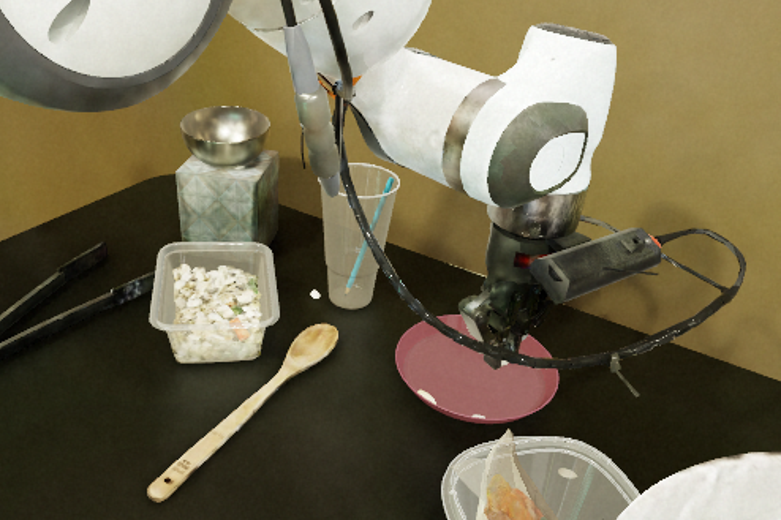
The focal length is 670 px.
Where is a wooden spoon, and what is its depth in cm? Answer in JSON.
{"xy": [302, 353], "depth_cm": 78.0}
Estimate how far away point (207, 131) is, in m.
0.965
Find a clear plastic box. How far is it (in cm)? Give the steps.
Position in the image: (184, 339)
Edge pixels: (152, 302), (278, 302)
Span in the image = 278 − 152 = 126 px
True span ≈ 13.9 cm
Depth = focal length × true span / span in the image = 670 × 13.9 / 126 = 73.9 cm
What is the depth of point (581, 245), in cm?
60.6
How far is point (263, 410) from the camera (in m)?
0.712
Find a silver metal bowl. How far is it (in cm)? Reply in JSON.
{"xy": [233, 136], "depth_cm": 97.6}
